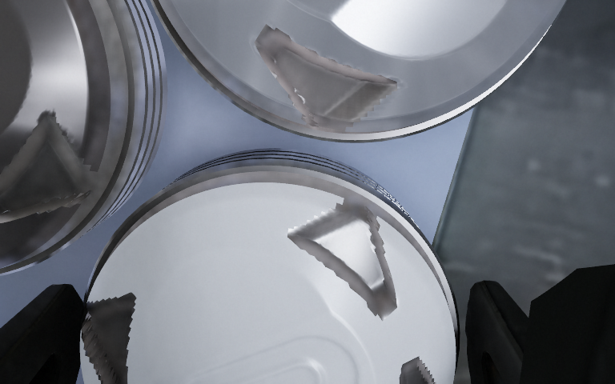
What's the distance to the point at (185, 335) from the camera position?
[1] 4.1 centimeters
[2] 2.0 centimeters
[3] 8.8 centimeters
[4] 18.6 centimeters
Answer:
[3] 8.8 centimeters
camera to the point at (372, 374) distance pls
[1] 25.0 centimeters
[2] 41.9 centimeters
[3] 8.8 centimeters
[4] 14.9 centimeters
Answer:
[3] 8.8 centimeters
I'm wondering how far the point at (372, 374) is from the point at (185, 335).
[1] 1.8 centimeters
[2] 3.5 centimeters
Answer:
[2] 3.5 centimeters
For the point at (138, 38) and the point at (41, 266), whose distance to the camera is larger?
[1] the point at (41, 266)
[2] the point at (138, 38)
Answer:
[1] the point at (41, 266)
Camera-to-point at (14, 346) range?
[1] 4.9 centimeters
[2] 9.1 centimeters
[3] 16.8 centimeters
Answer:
[2] 9.1 centimeters
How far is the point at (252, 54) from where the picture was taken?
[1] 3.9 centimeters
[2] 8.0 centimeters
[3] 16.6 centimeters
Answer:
[2] 8.0 centimeters
